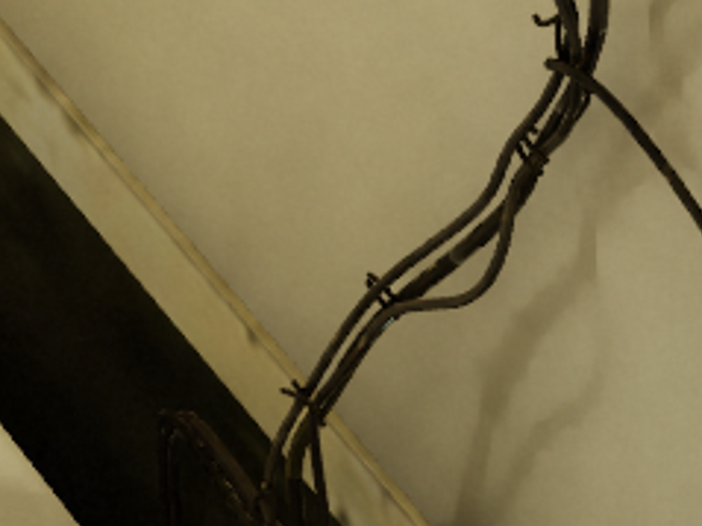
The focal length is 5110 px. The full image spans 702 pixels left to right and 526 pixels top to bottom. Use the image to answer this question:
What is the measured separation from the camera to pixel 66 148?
1799mm

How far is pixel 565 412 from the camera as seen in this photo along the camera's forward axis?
1561 mm

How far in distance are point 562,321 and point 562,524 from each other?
83 millimetres

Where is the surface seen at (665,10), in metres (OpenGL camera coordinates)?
(0.087, 0.070, -1.414)

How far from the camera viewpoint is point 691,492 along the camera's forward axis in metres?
1.512

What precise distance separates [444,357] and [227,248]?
13.5 centimetres

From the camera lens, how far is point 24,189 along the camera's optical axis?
1.845 meters

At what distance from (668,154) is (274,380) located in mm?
311

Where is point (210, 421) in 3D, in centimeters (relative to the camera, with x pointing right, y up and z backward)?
(-4.9, -5.5, -178.4)

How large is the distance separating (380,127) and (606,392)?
121 millimetres

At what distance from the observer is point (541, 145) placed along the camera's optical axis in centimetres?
147.0

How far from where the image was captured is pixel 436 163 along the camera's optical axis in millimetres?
1569

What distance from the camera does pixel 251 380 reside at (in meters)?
1.742

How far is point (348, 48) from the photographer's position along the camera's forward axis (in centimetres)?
159.0

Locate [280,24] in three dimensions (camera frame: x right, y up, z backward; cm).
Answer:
(-2.2, 7.6, -162.4)

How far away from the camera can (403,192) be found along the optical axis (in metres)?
1.596
